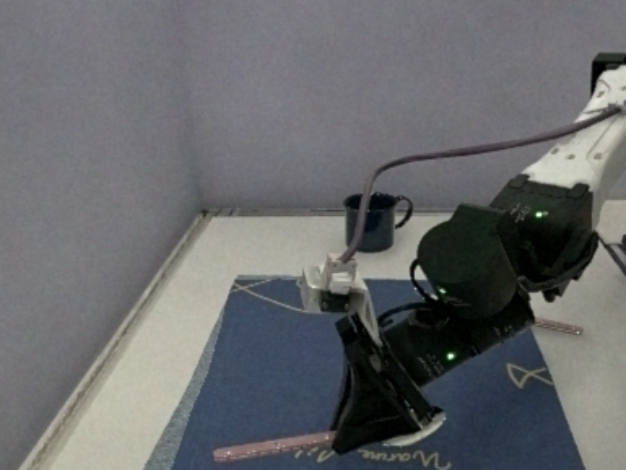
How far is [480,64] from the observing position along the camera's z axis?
1165 mm

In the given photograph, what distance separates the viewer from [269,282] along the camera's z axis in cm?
95.6

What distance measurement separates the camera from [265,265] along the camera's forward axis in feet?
3.33

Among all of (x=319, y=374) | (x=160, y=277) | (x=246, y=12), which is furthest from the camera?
(x=246, y=12)

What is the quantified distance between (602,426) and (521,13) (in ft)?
2.48

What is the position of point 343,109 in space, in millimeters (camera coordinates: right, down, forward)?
(51, -240, 1211)

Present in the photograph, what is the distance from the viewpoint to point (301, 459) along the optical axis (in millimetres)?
595

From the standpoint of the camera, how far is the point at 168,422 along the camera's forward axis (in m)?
0.65

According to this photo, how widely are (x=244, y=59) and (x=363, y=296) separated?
84.0 cm

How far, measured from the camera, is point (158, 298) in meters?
0.94

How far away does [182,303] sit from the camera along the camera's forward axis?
90.3 cm

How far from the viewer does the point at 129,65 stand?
92.7 centimetres

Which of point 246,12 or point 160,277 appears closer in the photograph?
point 160,277

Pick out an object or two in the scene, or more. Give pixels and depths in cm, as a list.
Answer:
- spoon (230, 452): 51.7 cm

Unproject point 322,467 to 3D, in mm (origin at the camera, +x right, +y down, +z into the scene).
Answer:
(8, 239, 585)

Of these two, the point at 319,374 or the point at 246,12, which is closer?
the point at 319,374

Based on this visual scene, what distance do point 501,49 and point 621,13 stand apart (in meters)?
0.19

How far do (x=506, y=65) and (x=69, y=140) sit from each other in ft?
2.63
